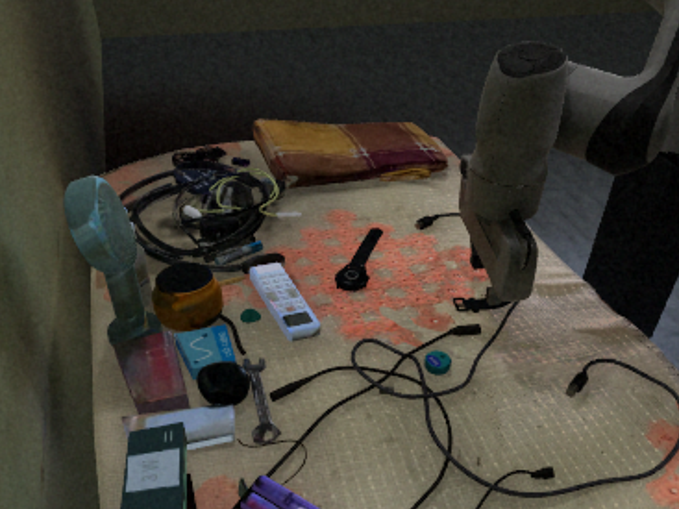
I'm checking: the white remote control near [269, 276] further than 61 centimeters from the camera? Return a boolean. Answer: true
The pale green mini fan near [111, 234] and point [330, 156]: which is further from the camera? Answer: point [330, 156]
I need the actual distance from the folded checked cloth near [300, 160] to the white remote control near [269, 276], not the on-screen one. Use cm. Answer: 31.9 centimeters
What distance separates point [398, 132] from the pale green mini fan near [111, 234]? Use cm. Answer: 70.3 centimeters
